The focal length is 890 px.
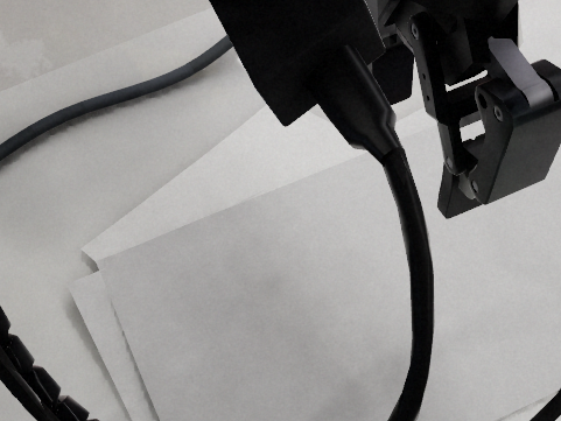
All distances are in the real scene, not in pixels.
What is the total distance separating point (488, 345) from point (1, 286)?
26.3cm

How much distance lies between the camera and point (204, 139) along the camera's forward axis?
555mm

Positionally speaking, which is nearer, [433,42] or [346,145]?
[433,42]

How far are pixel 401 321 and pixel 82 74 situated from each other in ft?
0.996

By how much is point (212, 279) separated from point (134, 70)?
0.669 ft

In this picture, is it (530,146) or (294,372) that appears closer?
(530,146)

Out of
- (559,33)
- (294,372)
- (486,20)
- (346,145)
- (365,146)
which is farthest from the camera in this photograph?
(559,33)

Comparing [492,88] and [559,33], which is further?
[559,33]

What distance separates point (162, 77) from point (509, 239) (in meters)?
0.253

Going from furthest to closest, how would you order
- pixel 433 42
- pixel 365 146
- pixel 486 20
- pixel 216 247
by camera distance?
pixel 216 247 > pixel 433 42 > pixel 486 20 > pixel 365 146

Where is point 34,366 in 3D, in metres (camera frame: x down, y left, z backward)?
(0.047, 0.074, -0.266)

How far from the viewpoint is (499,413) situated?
1.307 ft

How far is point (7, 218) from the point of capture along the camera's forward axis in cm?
52.6

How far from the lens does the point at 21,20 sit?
0.668m

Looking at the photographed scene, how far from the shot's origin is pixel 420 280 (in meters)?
0.207

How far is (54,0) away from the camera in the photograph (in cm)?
68.2

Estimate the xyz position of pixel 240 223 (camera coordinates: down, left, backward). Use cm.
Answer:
(0.7, 2.2, -49.4)

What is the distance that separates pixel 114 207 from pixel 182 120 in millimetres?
80

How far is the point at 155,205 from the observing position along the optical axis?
514 mm

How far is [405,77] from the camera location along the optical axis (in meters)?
0.420

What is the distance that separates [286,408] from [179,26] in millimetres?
329

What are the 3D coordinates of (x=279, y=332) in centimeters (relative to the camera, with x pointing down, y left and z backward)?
(6.1, 0.1, -44.0)

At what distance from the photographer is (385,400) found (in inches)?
16.10
